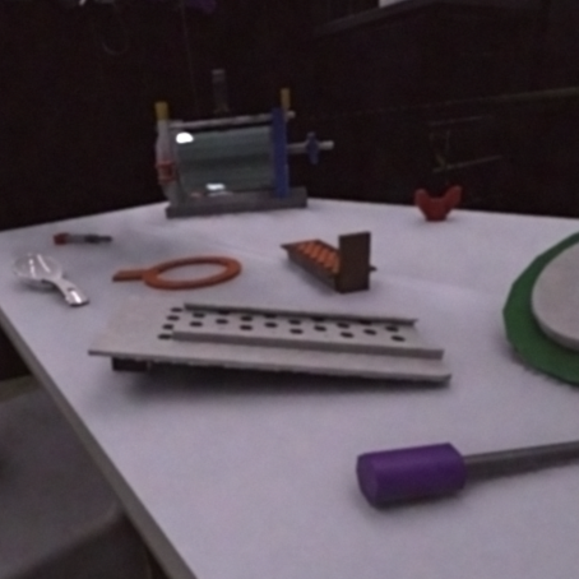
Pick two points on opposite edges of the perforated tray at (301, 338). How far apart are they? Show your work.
Actual span ≈ 16.3 cm
Edge pixels: (100, 332), (426, 342)
Apparent span = √((426 − 100)² + (342 − 332)²) = 326 px
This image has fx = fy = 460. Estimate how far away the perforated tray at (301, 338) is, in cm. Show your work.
Distance from the camera = focal length × actual span / apparent span = 460 × 16.3 / 326 = 23.0 cm
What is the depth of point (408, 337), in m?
0.239
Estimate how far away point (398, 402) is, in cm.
20.0
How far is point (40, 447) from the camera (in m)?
0.804
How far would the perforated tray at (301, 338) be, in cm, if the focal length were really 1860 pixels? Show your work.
Distance from the camera = focal length × actual span / apparent span = 1860 × 16.3 / 326 = 93.0 cm
